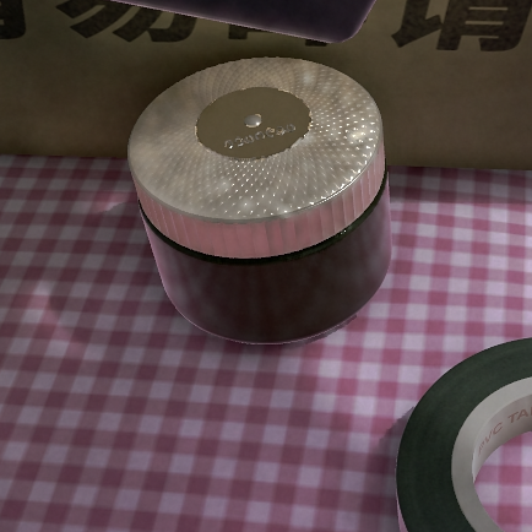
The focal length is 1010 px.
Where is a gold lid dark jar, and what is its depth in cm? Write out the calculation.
Position in the image: (319, 273)
Endpoints: (160, 277), (392, 240)
Size in the image = sqrt((392 - 160)^2 + (277 - 240)^2) = 235 px
Physical size ≈ 5.1 cm
Distance = focal length * physical size / size in the image = 1010 * 5.1 / 235 = 21.9 cm
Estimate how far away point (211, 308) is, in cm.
21.6
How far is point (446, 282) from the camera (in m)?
0.233
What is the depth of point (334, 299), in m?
0.217
